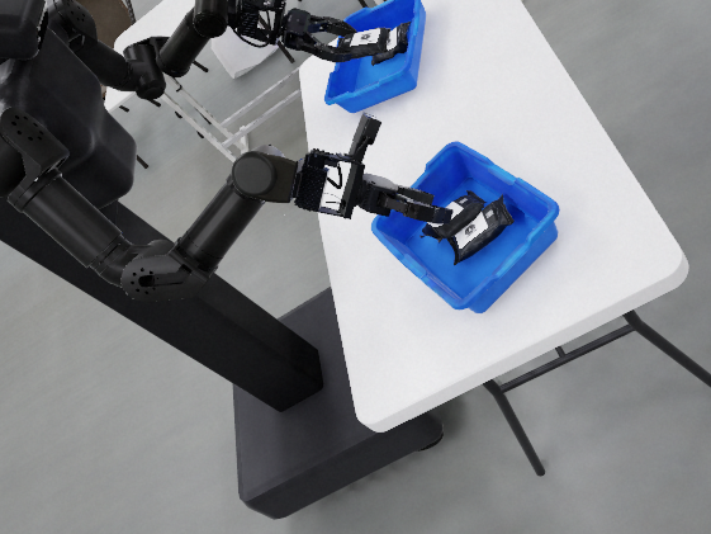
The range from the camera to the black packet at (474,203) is 1.32 meters.
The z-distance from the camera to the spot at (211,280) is 1.85 meters.
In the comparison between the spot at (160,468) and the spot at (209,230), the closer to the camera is the spot at (209,230).
